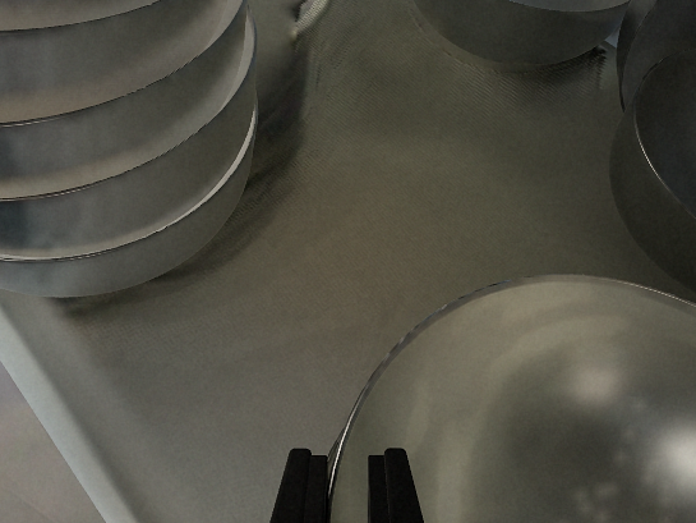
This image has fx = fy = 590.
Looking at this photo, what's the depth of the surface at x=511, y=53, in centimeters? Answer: It's about 26.5 centimeters away.
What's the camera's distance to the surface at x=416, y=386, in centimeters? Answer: 13.6 centimeters or so.
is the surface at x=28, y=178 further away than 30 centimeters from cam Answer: no
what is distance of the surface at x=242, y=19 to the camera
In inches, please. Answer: The camera is 5.9 inches from the surface at x=242, y=19.
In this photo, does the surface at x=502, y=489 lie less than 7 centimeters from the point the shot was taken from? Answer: no
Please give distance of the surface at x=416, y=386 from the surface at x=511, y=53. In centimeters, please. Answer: Close to 18.6 centimeters.
